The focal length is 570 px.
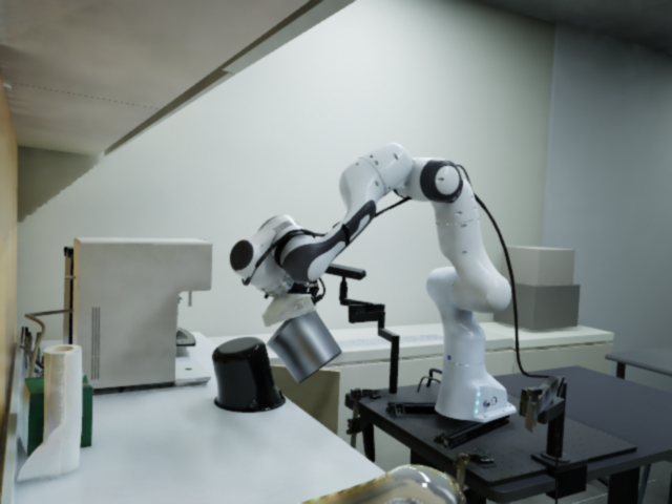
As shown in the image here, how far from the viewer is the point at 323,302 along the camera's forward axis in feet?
9.712

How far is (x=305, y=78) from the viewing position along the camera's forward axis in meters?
2.819

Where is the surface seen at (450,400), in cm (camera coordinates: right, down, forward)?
(30.3, 39.2, 149.6)

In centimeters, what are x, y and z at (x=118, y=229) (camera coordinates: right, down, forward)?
(-94.4, -9.8, 245.6)

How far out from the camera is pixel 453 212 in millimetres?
1424

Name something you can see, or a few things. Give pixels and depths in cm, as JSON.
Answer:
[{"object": "black bucket", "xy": [254, 372], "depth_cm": 133.0}, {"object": "silver gray bucket", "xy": [297, 353], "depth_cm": 145.0}, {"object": "white paper towel roll", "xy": [65, 402], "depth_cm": 96.2}, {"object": "silver gray drink machine", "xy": [117, 310], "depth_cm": 139.3}]

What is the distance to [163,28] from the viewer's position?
686 mm

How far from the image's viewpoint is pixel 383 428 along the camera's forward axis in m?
1.570

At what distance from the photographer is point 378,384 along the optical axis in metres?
2.597

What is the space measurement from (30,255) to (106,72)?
1.653 m

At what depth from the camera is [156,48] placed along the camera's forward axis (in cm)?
77.1

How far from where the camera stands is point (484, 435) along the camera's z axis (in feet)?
4.818

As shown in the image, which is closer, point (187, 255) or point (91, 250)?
point (91, 250)

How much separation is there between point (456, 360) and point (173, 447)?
0.745 meters

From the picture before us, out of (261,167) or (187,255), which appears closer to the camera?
(187,255)

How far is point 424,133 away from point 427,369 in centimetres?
131.2

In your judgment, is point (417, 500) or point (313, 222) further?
point (313, 222)

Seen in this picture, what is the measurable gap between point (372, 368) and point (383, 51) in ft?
5.438
